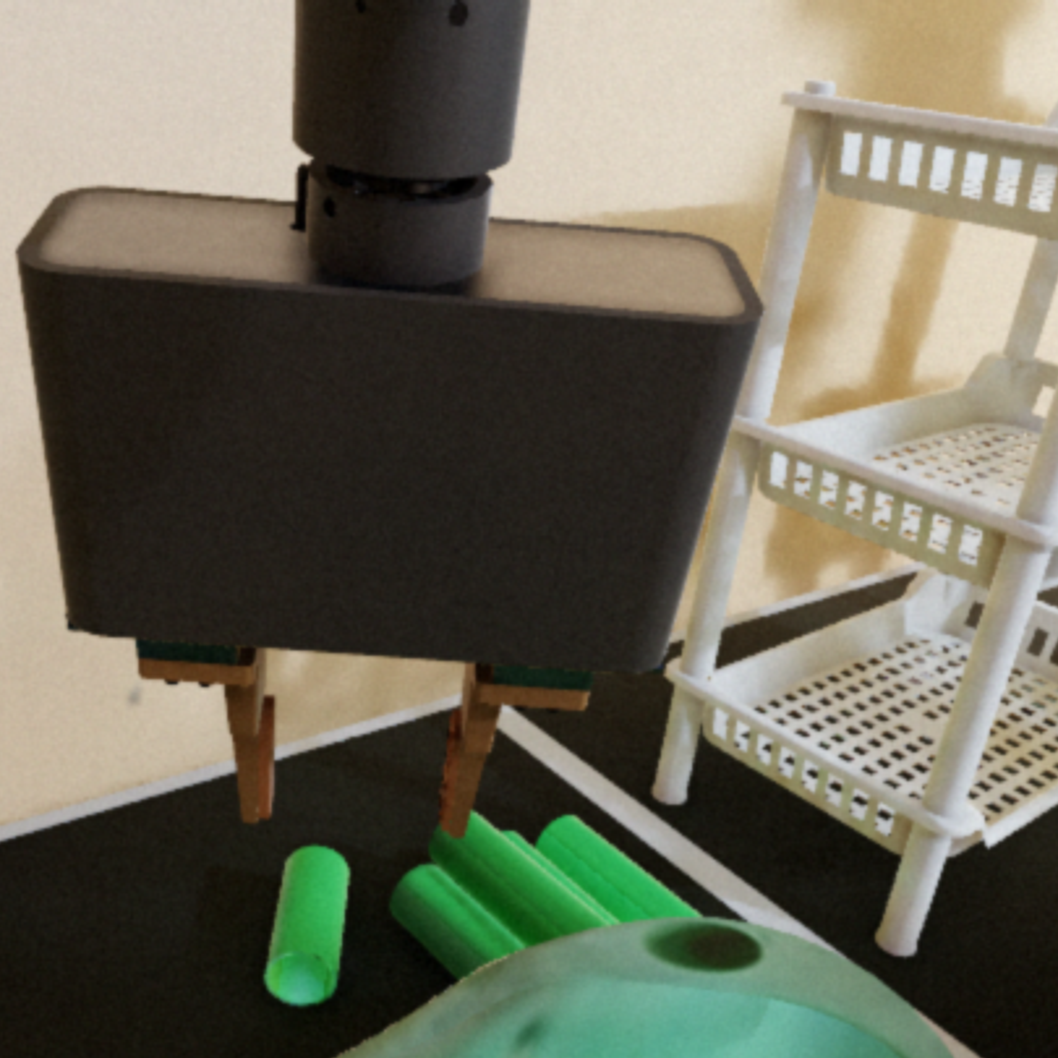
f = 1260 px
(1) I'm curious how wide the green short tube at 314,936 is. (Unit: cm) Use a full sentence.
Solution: To grasp the green short tube at 314,936, the gripper must open about 3.0 cm.
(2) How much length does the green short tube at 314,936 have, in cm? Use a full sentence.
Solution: Taking its longest dimension, the green short tube at 314,936 measures about 7.5 cm.
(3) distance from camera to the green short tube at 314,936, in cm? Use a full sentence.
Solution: Along the camera's viewing axis, the green short tube at 314,936 is 53.4 cm out.
